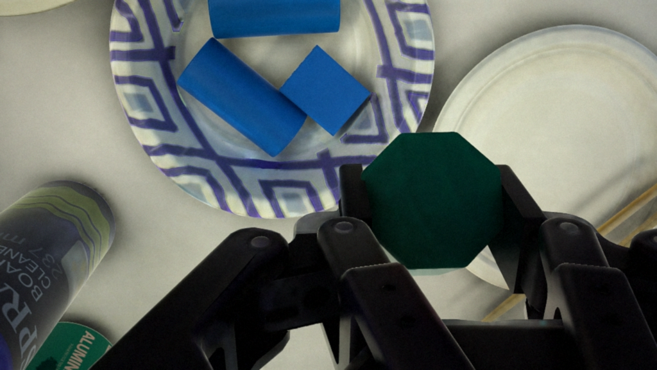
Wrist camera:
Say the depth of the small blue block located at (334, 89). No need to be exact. 28 centimeters
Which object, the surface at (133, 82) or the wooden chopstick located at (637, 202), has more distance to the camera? the wooden chopstick located at (637, 202)
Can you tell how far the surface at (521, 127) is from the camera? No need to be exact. 32 centimeters
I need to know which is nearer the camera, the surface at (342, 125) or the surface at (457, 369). the surface at (457, 369)
